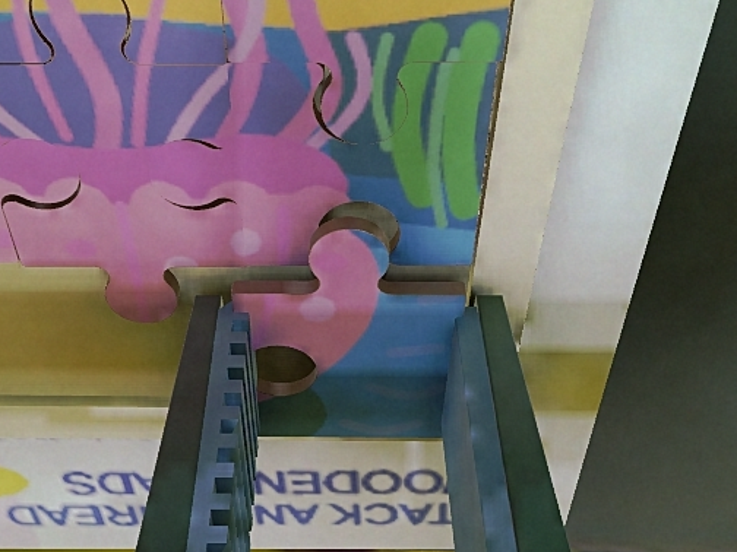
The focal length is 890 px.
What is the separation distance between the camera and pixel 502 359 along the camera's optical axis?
4.33 inches

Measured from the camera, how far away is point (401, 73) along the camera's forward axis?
0.099m

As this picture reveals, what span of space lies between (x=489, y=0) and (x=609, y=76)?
0.019m

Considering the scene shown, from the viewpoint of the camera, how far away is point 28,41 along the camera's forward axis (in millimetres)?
95

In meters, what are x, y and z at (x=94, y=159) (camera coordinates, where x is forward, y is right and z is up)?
(0.106, -0.033, 0.014)

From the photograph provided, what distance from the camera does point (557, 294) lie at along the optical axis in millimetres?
128

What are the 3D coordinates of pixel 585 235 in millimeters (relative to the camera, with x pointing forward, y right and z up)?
(120, 29, 5)

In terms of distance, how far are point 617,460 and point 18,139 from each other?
165mm

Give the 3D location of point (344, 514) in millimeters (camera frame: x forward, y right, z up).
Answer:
(166, -4, -45)

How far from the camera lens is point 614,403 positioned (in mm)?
203

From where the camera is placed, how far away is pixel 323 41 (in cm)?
9.6

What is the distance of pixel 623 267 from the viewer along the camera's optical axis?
12.5 centimetres

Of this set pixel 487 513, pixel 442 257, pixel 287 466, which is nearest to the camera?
pixel 487 513

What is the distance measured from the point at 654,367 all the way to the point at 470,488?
0.104m

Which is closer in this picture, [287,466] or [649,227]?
[649,227]

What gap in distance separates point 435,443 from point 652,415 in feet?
0.252

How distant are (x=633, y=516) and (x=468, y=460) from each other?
0.488 feet

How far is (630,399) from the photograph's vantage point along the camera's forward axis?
202 millimetres

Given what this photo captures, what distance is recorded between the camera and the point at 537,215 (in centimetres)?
11.3

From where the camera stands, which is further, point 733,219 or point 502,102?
point 733,219

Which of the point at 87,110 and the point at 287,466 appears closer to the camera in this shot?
the point at 87,110

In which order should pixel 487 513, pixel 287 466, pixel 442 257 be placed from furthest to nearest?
pixel 287 466
pixel 442 257
pixel 487 513
